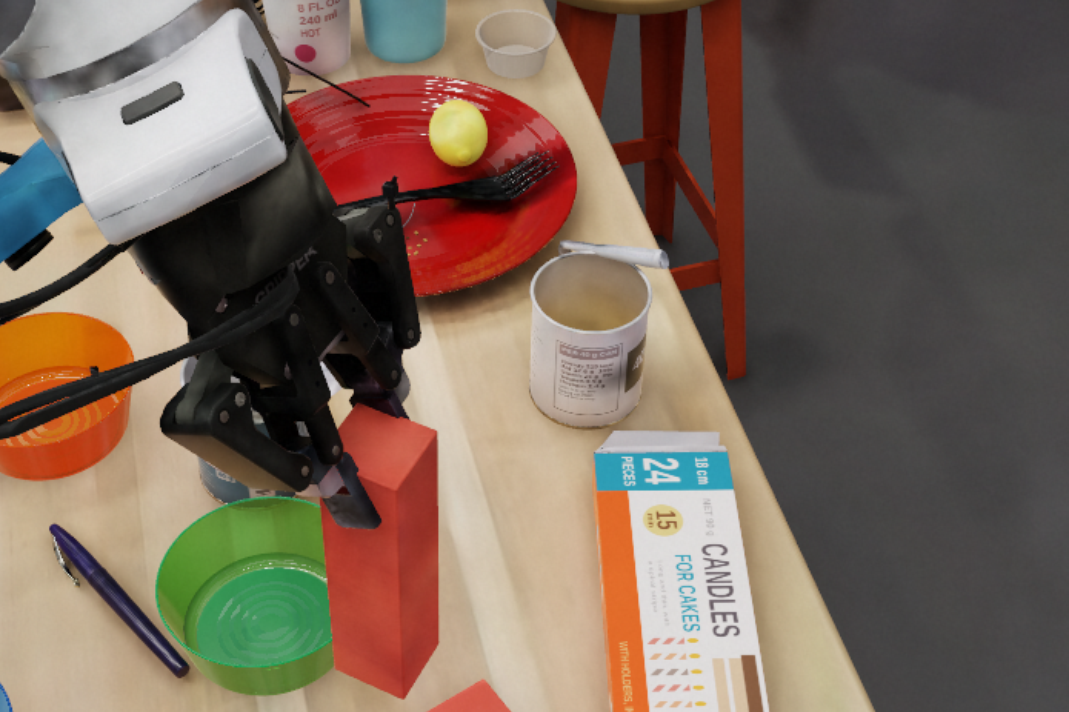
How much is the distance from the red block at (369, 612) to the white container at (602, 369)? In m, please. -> 0.350
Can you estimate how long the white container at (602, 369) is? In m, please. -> 0.119
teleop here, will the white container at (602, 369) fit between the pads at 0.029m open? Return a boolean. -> False
